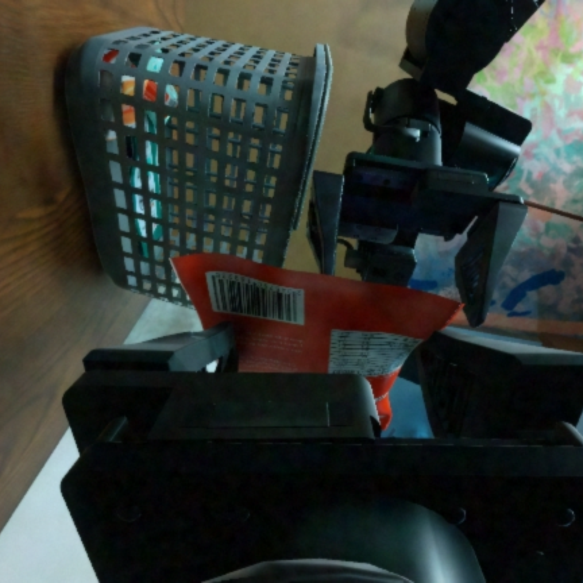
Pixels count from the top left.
How much is the width of the grey plastic basket?
A: 393 mm
B: 280 mm
Answer: B
Estimate depth: the grey plastic basket.
A: 2326 mm
B: 441 mm
C: 767 mm
D: 1336 mm
Answer: B
What would the grey plastic basket measure tip to tip?
A: 1186 mm
B: 251 mm
C: 707 mm
D: 421 mm
Answer: D
